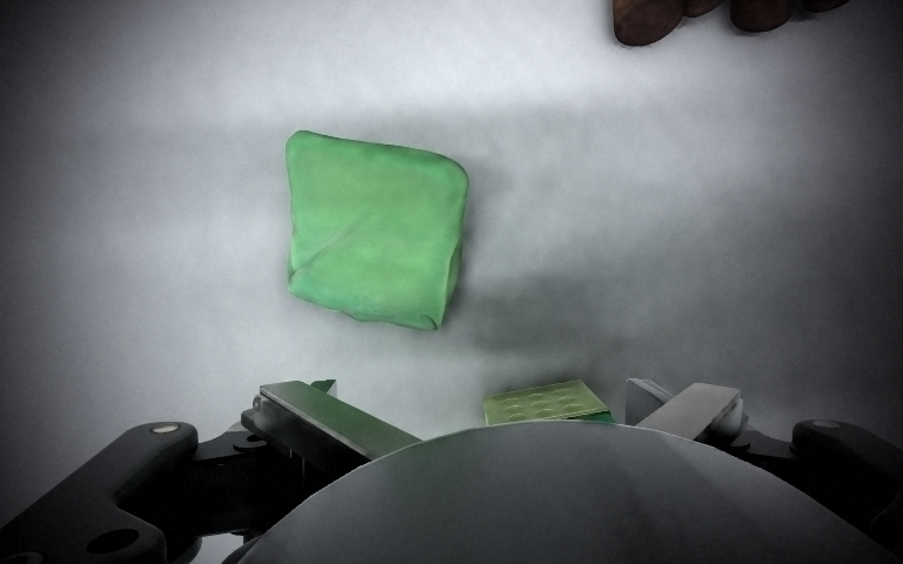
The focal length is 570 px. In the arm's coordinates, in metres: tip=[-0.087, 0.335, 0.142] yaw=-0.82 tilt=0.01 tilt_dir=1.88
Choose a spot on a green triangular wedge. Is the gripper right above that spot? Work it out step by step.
Green triangular wedge: at (366, 210)
Going straight down, the gripper lands at: (470, 334)
Error right in the picture: about -0.046 m
Error up in the picture: about 0.062 m
Picture right, in the arm's axes = (cos(yaw), sin(yaw)) = (cos(-0.82), sin(-0.82)) = (0.682, -0.731)
Picture up, in the arm's axes = (-sin(yaw), cos(yaw)) = (0.731, 0.682)
Move = error right * picture right + error up * picture up = -0.046 * (0.682, -0.731) + 0.062 * (0.731, 0.682) = (0.014, 0.076) m
New position = tip + move = (-0.087, 0.335) + (0.014, 0.076) = (-0.073, 0.411) m
Length of the move = sqrt(0.014^2 + 0.076^2) = 0.077 m
Lined up (within 0.02 m)? 0.077 >= 0.02, so no
